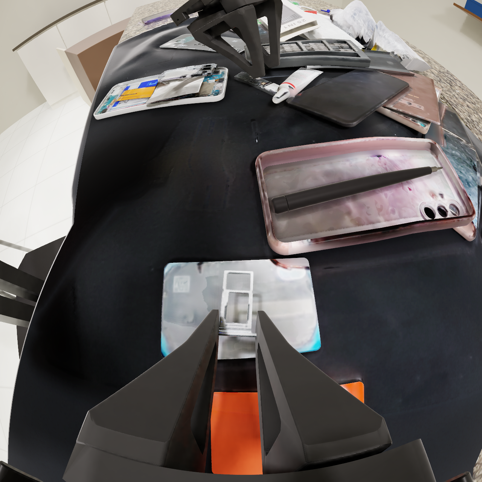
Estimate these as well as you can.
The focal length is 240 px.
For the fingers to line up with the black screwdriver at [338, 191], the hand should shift 64 mm right.
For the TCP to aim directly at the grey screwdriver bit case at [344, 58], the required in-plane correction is 127 mm right and 191 mm up.
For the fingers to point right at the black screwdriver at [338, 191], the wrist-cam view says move up.
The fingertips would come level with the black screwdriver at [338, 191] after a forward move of 62 mm.
